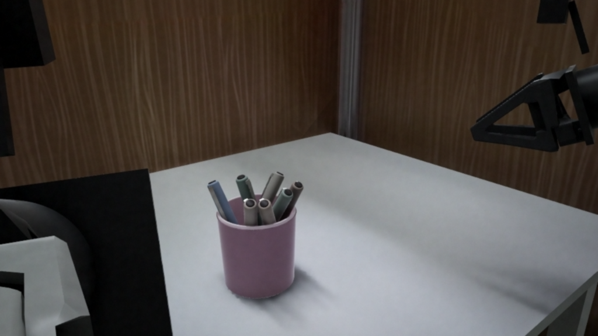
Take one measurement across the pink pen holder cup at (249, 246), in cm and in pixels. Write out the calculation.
Real span ≈ 8.5 cm
Edges: (220, 246), (294, 248)
Span in pixels = √((294 − 220)² + (248 − 246)²) = 74 px
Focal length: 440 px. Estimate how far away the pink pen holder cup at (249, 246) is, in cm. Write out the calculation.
Distance = focal length × real span ÷ span in pixels = 440 × 8.5 ÷ 74 = 50.5 cm
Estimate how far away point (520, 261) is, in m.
0.578
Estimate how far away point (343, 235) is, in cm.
64.7
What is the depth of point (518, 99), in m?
0.418
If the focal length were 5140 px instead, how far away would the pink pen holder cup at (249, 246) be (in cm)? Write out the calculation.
Distance = focal length × real span ÷ span in pixels = 5140 × 8.5 ÷ 74 = 590.4 cm
